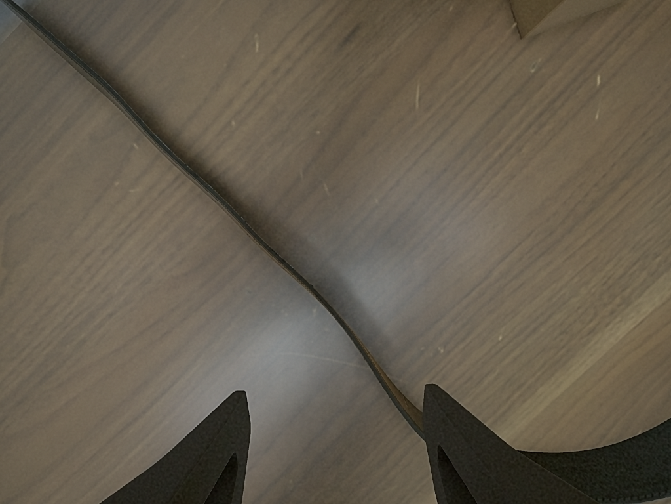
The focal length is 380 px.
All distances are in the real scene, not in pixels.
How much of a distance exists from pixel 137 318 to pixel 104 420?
6.1cm

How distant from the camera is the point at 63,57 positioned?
0.637ft

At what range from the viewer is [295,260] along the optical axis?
21.0 cm

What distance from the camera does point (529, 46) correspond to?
0.203 meters

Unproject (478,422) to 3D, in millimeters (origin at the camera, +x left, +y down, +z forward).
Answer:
(-29, 35, 79)

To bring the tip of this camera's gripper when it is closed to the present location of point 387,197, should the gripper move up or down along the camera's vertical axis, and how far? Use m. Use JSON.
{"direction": "up", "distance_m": 0.071}

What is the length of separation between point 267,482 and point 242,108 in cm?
20.8

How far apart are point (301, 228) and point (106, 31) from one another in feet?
0.466

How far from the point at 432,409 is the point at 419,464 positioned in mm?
152

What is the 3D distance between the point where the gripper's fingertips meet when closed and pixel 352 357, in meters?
0.111

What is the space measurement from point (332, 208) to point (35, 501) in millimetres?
235

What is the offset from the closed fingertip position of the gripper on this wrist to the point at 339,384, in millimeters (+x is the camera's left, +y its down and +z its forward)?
(-2, 32, 110)

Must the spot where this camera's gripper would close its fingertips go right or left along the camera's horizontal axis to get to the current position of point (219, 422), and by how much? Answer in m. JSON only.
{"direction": "left", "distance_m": 0.025}

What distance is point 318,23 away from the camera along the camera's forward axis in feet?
0.658

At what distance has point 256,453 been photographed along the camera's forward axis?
217 millimetres

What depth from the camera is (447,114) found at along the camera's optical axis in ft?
0.674

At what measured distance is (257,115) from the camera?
0.667ft

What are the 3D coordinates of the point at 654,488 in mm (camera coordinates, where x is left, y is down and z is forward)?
(-168, 124, 202)

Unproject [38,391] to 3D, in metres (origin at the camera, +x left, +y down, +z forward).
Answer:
(0.164, 0.077, 0.212)

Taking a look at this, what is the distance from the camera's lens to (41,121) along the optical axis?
201mm

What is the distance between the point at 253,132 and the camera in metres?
0.204

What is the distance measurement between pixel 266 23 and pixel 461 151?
123 mm
